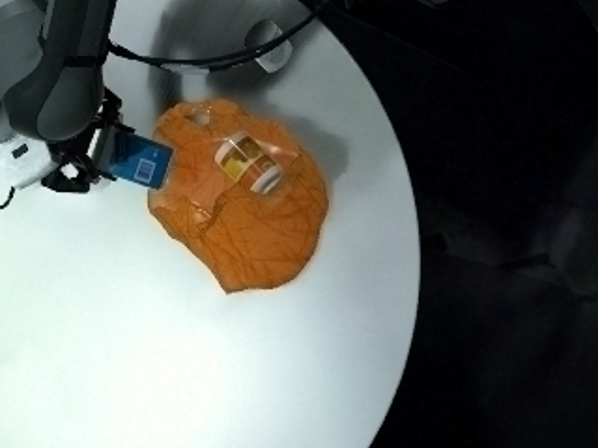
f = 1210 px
Q1. Please report the distance between the lens and the point at (522, 196). Measure in m.
A1. approx. 2.56 m

Q2. depth from camera for the small container @ (114, 152)
Measure in m.
A2. approx. 1.46 m

Q3. Which one is closer up, the point at (99, 70) or the point at (271, 28)?
A3. the point at (99, 70)

Q4. Measure the supplement bottle @ (243, 154) to the small container @ (114, 152), straight line. Measure in m.
A4. approx. 0.16 m

Q5. Which is further into the scene, the point at (85, 269) or the point at (554, 187)?
A5. the point at (554, 187)

Q6. Depth to the point at (234, 361), please. Measure in m.
A6. approx. 1.55 m

Q7. Compared to the supplement bottle @ (243, 154), how much farther from the lens is the point at (449, 45)? Measure in m.
A7. approx. 0.93 m

Q8. How far is the point at (449, 45) located from the point at (85, 269)? Measure in m.
A8. approx. 1.12 m

